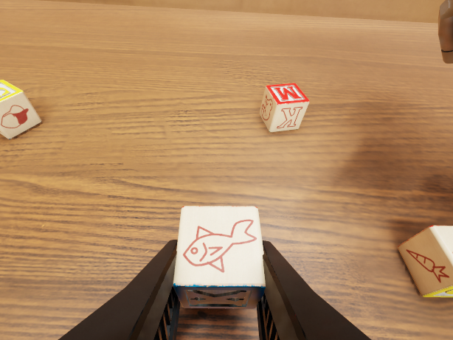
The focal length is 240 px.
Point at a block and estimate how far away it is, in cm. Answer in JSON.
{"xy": [218, 265], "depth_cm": 7.8}
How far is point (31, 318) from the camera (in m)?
0.122
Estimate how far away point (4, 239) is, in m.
0.146
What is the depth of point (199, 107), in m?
0.238
